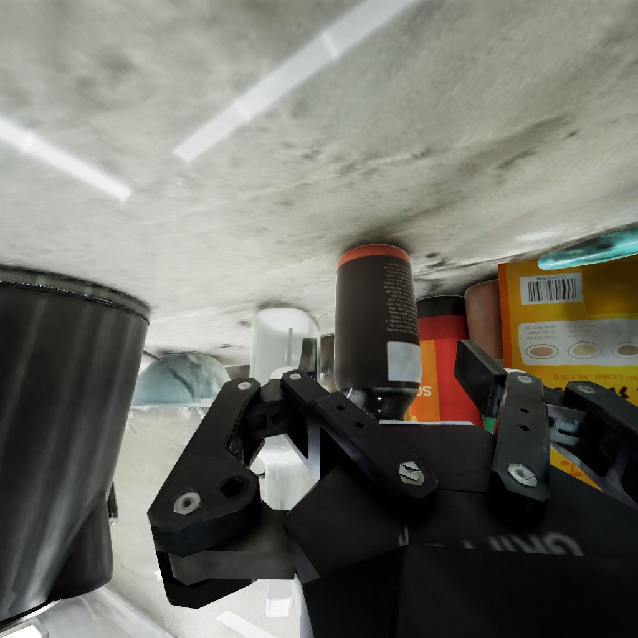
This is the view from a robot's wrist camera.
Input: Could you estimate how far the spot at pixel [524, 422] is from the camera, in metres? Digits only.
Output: 0.085
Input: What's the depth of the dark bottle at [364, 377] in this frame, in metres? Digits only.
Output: 0.163
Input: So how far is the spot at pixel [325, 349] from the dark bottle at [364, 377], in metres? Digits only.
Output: 0.257
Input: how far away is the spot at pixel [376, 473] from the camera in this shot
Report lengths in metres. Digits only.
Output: 0.071
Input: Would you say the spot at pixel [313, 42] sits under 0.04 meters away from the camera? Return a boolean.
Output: False
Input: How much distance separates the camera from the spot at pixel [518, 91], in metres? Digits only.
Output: 0.098
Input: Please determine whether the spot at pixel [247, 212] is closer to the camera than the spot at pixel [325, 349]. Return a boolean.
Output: True
